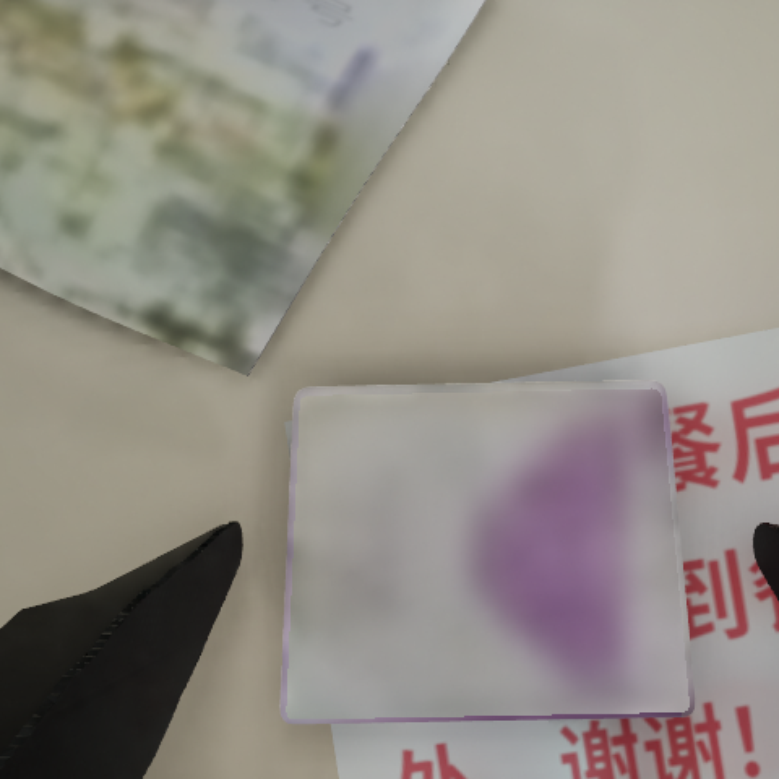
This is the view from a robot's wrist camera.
Compared with the fingertips, the spot at pixel (226, 330) sits off to the side by 2 in to the left.
The left/right gap between the gripper fingers and the spot at pixel (153, 31) measures 3 in to the left.
Measured at the fingertips, my distance to the spot at pixel (411, 101) is 3 in.
